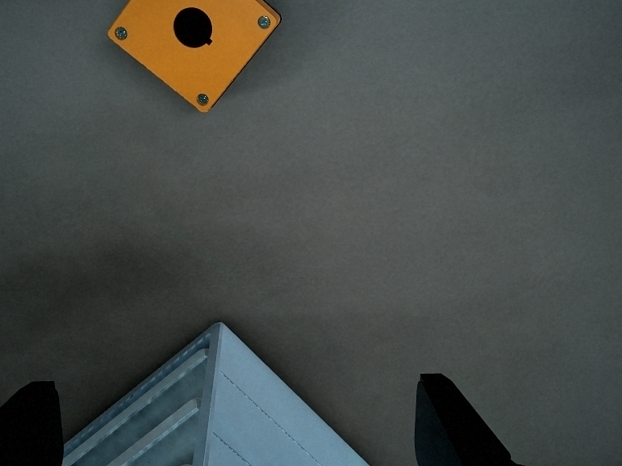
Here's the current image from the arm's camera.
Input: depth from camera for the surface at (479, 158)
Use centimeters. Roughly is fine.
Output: 47 centimeters
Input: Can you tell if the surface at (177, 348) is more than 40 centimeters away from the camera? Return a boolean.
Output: True
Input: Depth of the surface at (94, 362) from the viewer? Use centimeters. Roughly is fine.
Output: 52 centimeters
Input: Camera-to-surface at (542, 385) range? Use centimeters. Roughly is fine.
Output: 55 centimeters
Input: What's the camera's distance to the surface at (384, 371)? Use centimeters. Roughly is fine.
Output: 54 centimeters
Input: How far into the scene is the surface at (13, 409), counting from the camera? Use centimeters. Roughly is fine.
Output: 13 centimeters
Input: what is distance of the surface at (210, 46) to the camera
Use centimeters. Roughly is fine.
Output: 36 centimeters
